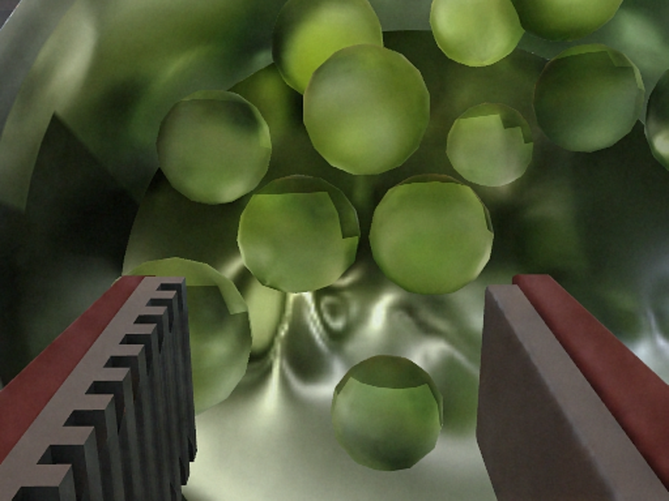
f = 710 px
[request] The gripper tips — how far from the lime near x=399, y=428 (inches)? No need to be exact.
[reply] 2 in
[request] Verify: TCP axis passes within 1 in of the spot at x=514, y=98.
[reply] No
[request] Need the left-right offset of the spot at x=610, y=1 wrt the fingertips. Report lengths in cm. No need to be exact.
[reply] Right by 5 cm
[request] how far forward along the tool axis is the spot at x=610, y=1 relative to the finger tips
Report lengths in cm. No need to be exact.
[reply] 8 cm
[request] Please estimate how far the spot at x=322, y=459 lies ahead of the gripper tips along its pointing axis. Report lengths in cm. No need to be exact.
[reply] 5 cm
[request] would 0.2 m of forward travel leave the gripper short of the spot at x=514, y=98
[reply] No
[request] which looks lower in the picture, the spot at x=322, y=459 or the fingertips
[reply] The spot at x=322, y=459
